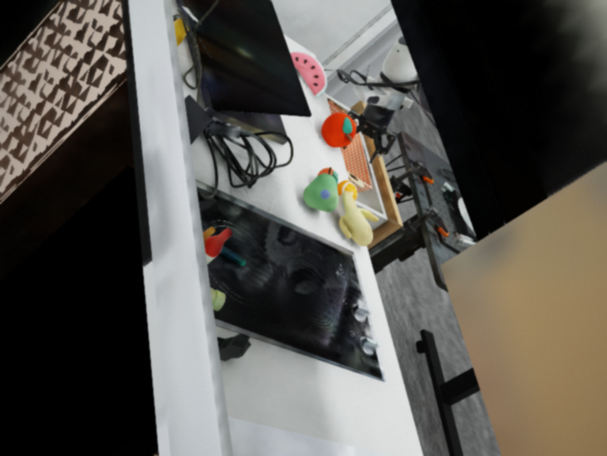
From the viewpoint of this photo, the green pear plush toy near (328, 195) is 1.83 meters away.
Between the black power brick near (201, 123) and the watermelon slice plush toy near (307, 61), the greater distance from the camera belongs to the watermelon slice plush toy.
From the lens, the yellow plush toy near (356, 229) is about 1.90 meters away.
The vector from the green pear plush toy near (328, 195) to the watermelon slice plush toy near (307, 61) has a length of 0.50 meters.
The estimated depth of the red plush toy near (341, 134) from the camera is 2.08 meters.
The camera is separated from the spot at (570, 374) by 0.84 meters.
The spot at (446, 35) lies at roughly 1.16 meters from the camera.
